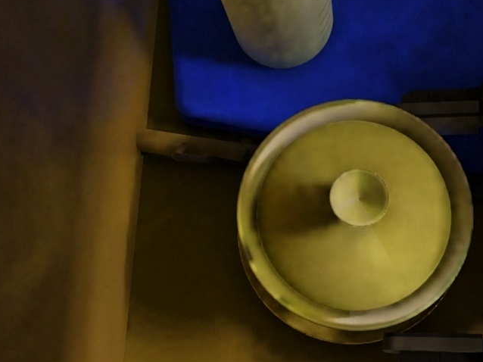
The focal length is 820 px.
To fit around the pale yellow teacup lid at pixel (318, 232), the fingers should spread 74 mm.
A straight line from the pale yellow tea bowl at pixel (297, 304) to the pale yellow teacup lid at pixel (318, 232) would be 28 mm long.
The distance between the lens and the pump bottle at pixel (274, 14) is 315 mm.
